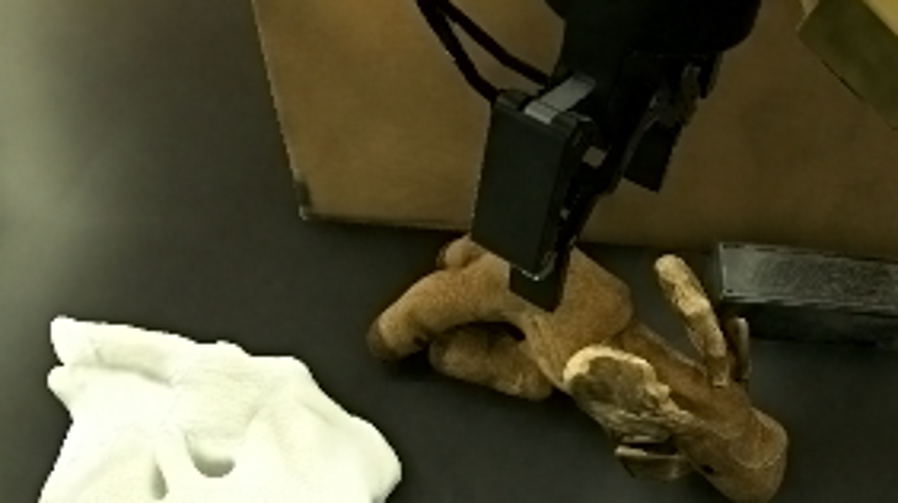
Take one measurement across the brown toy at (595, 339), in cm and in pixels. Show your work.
Physical size ~ 18.9 cm
Opposite edges: (436, 266), (780, 424)
Size in the image = sqrt((780 - 436)**2 + (424 - 266)**2) = 379 px
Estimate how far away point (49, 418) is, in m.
0.436
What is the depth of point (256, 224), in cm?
54.3
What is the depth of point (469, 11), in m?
0.404
